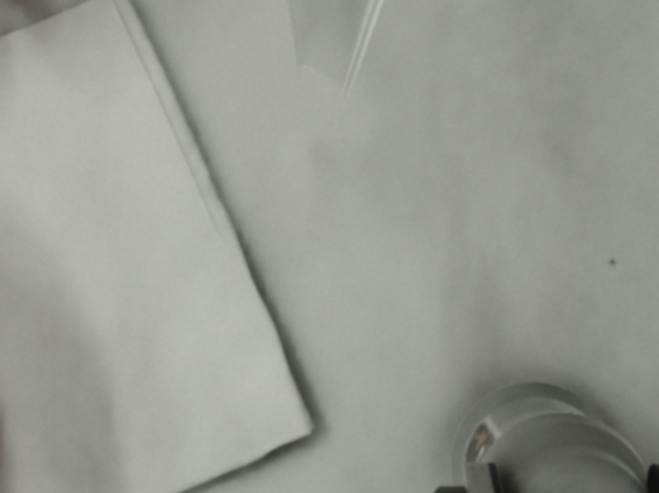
[request] From the camera's point of view, is the point at (55, 346) more than 4in away?
A: No
B: Yes
[reply] B: Yes
[request] Could you work out the distance between the point at (355, 450) and the point at (17, 391)?
A: 0.8in
B: 1.4in
C: 3.9in
D: 2.3in
[reply] C: 3.9in
[request] How far back from the lens is the point at (142, 331)?
A: 4.6in
B: 9.4in
C: 1.1in
D: 2.3in
[reply] B: 9.4in
[request] Along the viewing direction, how far away is the point at (633, 74)?
A: 9.2in
B: 6.5in
[reply] A: 9.2in
[request] Can you tell how far the point at (166, 251) is from the camera?
A: 4.3in
B: 45.4in
C: 9.4in
D: 20.7in
[reply] C: 9.4in
[request] Quick check: how far is the point at (307, 440) from the point at (633, 74)?
A: 13.9in
B: 5.7in
C: 21.8in
D: 8.9in
[reply] B: 5.7in
[request] Estimate the distance between the camera and the point at (307, 440).
A: 9.3in
B: 5.9in
[reply] A: 9.3in
